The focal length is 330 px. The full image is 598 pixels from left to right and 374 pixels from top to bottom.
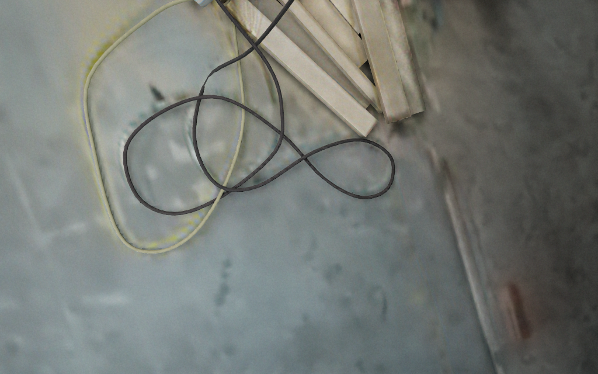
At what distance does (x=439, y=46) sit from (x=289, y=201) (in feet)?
1.378

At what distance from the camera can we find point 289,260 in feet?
2.109

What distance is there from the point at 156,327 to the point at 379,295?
44.3 centimetres

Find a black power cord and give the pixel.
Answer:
(246, 53)

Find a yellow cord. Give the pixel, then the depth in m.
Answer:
(123, 239), 0.601 m

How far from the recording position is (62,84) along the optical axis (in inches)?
22.63

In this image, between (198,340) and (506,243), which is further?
(506,243)

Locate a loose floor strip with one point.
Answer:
(304, 14)

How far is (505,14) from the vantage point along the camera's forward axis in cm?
65.0

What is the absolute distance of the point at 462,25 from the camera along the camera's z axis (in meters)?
0.642

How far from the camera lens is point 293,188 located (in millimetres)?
631

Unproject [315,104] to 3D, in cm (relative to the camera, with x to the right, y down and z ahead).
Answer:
(3.0, -15.7, 62.2)

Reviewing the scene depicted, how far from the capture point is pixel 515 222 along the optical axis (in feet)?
2.262

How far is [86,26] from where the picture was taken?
1.873 ft

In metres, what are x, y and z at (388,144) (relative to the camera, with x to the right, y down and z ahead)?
(0.175, -0.083, 0.644)

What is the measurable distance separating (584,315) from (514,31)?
2.072ft

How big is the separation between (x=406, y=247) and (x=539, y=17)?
533mm

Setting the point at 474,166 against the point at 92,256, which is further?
the point at 474,166

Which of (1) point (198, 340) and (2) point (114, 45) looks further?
(1) point (198, 340)

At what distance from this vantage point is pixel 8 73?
0.565 metres
